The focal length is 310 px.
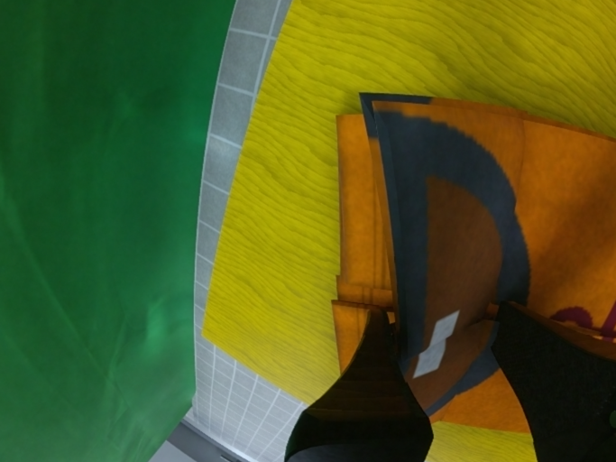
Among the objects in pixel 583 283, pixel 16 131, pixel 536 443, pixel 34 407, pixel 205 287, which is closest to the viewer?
pixel 536 443

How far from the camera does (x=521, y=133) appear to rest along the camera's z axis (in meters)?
0.08

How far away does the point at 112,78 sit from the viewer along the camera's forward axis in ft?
0.52

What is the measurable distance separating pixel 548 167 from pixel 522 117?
0.02m

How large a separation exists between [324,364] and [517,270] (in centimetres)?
14.4

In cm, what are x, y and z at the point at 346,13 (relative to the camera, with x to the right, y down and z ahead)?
(1.4, -8.5, 9.8)

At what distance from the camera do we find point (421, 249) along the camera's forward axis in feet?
0.25

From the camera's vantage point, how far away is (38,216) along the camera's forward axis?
0.486ft

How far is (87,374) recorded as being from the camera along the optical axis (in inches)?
9.58

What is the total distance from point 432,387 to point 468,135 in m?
0.10

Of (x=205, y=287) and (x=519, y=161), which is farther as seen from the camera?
(x=205, y=287)

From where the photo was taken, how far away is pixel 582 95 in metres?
0.07

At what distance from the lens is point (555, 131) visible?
0.07 metres

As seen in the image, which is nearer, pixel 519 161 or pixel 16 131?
pixel 519 161

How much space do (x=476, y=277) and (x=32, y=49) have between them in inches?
9.16

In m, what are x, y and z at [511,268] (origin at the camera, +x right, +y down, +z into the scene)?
(0.078, 0.014, 0.098)

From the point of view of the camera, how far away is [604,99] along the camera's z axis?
6.8 cm

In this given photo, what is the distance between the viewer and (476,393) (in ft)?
0.40

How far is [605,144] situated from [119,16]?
0.25 m

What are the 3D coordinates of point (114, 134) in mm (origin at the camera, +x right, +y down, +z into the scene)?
(-140, -70, 184)

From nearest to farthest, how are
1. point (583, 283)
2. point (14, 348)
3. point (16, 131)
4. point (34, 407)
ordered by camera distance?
point (583, 283), point (16, 131), point (14, 348), point (34, 407)

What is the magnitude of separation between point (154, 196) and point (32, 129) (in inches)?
5.71

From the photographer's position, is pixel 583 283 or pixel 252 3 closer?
pixel 583 283
